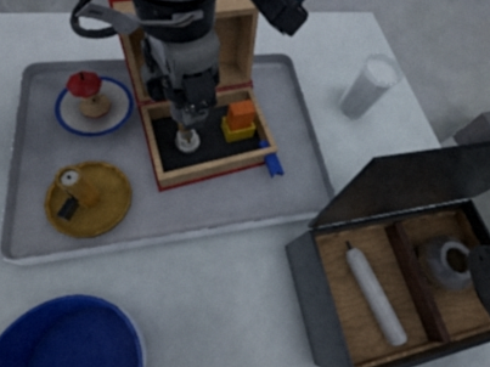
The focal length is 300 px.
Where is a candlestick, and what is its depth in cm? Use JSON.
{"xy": [69, 203], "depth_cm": 31.1}
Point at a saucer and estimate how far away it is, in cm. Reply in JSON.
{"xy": [75, 118], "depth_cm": 39.0}
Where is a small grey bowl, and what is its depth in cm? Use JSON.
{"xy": [432, 257], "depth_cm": 30.2}
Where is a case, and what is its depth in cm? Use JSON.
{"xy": [420, 182], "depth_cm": 23.3}
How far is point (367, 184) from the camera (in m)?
0.208
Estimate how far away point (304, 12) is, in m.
0.263
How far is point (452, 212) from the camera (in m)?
0.334
